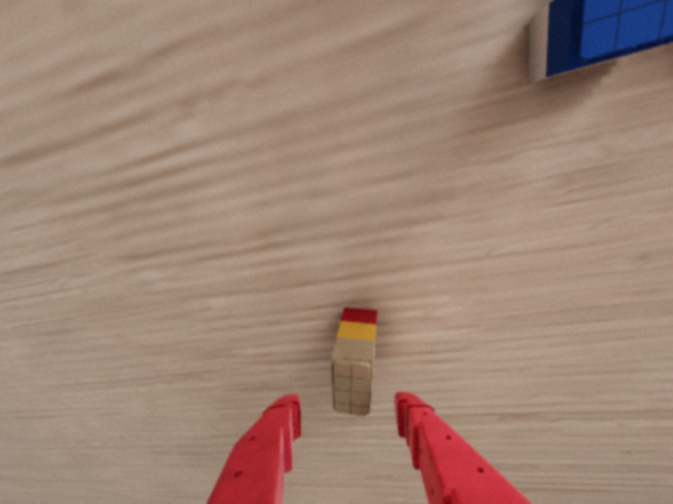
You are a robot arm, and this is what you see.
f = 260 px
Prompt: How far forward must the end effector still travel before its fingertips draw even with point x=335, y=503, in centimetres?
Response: ~10.8 cm

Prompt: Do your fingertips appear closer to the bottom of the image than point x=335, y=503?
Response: no

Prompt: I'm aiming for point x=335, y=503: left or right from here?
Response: left

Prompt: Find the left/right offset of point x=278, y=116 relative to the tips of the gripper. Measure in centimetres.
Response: left by 2.7 cm

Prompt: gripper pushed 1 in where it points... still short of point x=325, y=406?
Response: yes

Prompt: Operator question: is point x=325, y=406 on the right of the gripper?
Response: no

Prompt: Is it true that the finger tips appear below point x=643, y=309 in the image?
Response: yes

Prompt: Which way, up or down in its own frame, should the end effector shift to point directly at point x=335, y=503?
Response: down

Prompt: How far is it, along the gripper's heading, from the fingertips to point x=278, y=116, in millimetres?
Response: ~9 mm

